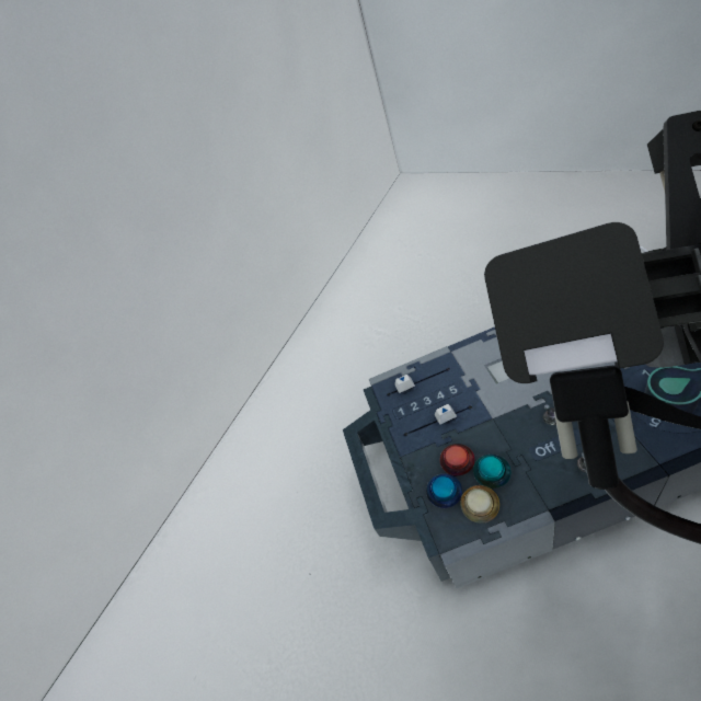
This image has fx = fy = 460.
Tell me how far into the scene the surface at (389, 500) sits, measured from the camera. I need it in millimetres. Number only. 528
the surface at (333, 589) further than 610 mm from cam No
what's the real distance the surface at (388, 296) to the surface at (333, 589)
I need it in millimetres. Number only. 442
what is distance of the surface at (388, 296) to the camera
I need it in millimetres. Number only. 753
